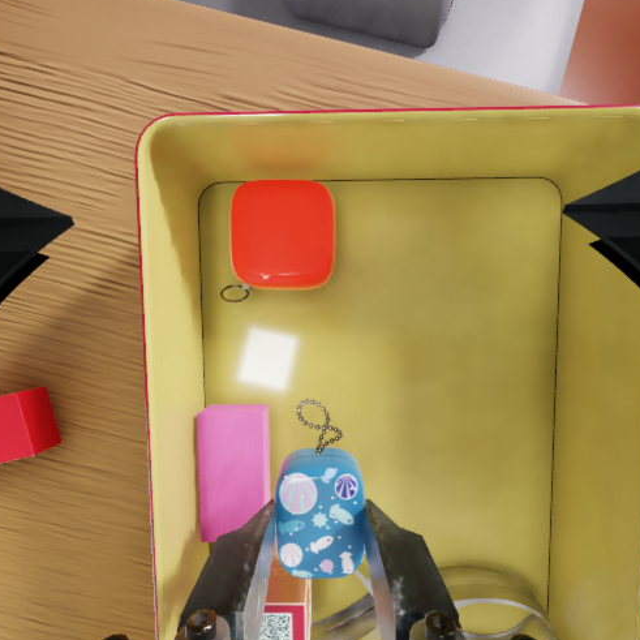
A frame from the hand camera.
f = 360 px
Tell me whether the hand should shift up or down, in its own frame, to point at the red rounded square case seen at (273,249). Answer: up
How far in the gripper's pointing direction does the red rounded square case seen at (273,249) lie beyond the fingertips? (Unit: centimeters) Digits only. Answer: 2.9
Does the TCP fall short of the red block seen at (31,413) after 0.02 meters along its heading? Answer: yep
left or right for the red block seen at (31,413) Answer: left
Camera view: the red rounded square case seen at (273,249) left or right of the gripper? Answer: left
